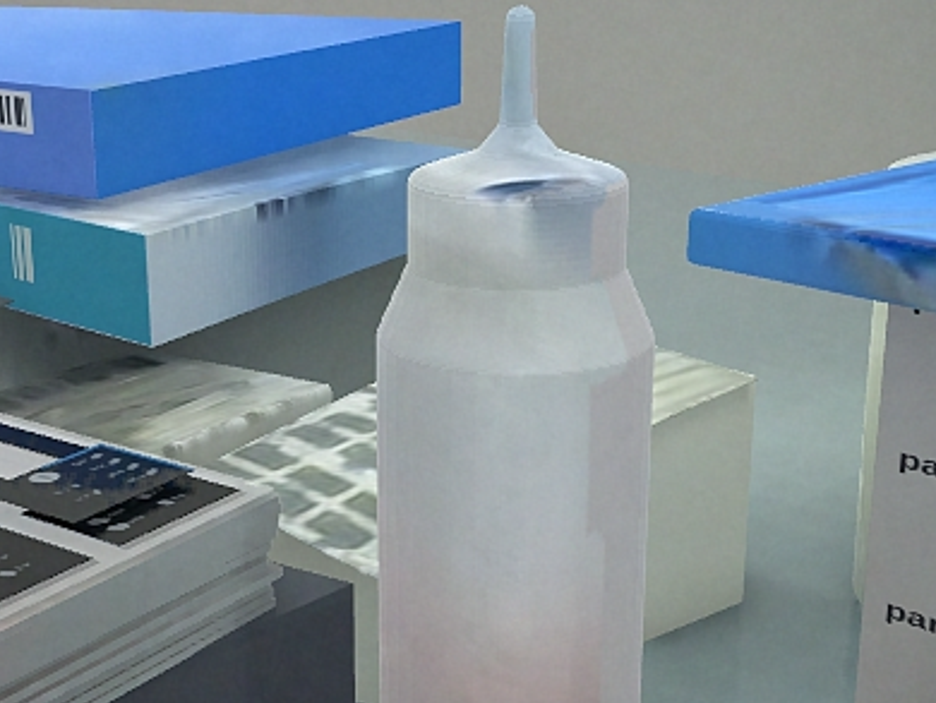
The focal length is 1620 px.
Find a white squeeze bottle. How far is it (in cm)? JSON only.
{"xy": [478, 466], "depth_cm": 34.2}
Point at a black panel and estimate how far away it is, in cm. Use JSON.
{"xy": [87, 488], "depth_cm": 40.0}
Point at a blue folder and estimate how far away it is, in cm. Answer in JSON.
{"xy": [858, 231], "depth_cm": 35.6}
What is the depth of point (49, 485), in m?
0.402
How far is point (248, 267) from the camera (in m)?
0.583
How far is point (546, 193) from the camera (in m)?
0.332
